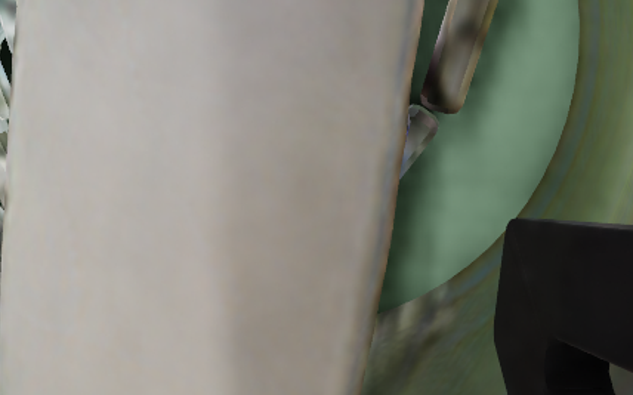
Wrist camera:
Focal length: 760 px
what depth is pixel x=360, y=166 at
Reply in plain English. -> Approximately 16.5 centimeters.
Given pixel x=287, y=265 and pixel x=403, y=178, return the one closer to the camera. Reply in plain English. -> Pixel x=287, y=265 is nearer.
Estimate the camera's range to pixel x=400, y=58. Reply in plain English. -> It's 16.1 centimeters away.
Estimate depth: pixel x=74, y=327. Reply in plain English. -> 19.1 centimeters.
Next, the distance between pixel x=360, y=166 and pixel x=74, y=327. Reply in plain English. -> ~8.5 centimeters
Could you estimate how far pixel x=263, y=306 is from the camera? Reply in plain English. -> Looks like 17.5 centimeters.
How much is the distance from pixel x=287, y=265 to pixel x=400, y=58? Reply in plain English. -> roughly 5.2 centimeters
